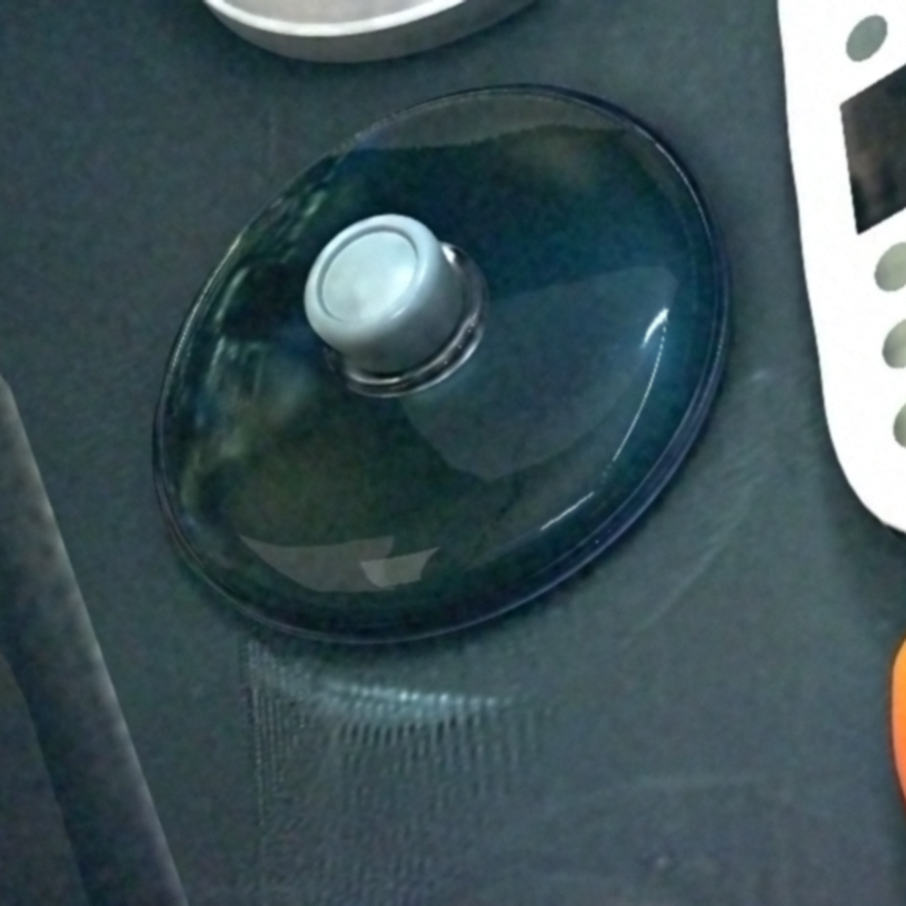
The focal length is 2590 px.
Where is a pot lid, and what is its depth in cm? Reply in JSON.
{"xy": [556, 268], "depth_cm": 45.3}
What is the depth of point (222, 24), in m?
0.55
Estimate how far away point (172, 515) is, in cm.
47.5
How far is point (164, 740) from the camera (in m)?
0.46
